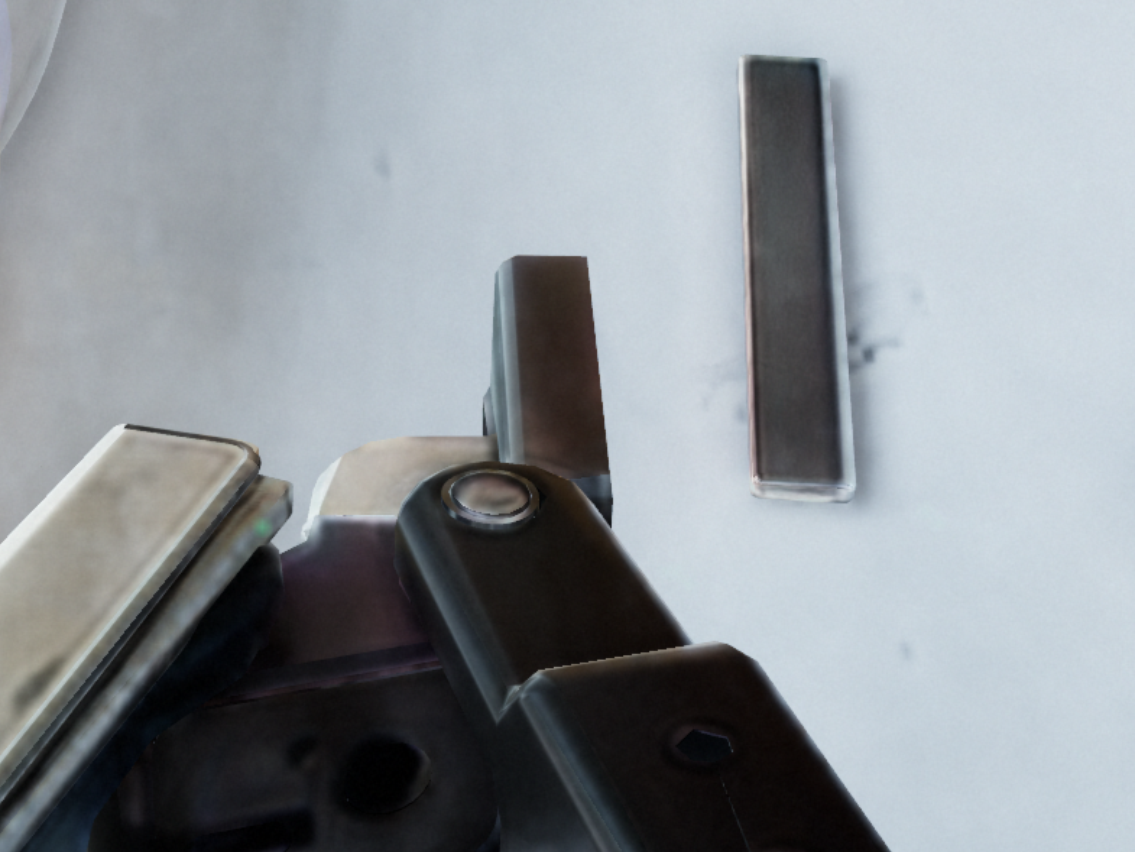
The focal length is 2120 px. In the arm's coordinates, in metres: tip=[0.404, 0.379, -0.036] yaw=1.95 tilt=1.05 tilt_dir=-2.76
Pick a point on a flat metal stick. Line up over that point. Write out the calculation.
Flat metal stick: pixel (814, 465)
Where the gripper would land: (786, 618)
Error right in the picture ≈ 0.003 m
Error up in the picture ≈ 0.015 m
Picture right, in the arm's axes = (cos(yaw), sin(yaw)) = (cos(1.95), sin(1.95)) = (-0.370, 0.929)
Picture up, in the arm's axes = (-sin(yaw), cos(yaw)) = (-0.929, -0.370)
Move = error right × picture right + error up × picture up = 0.003 × (-0.370, 0.929) + 0.015 × (-0.929, -0.370) = (-0.015, -0.003) m
New position = tip + move = (0.404, 0.379) + (-0.015, -0.003) = (0.389, 0.376) m
Length of the move = √((-0.015)² + (-0.003)²) = 0.015 m
Lined up before moving (within 0.02 m)? 0.015 < 0.02, so yes
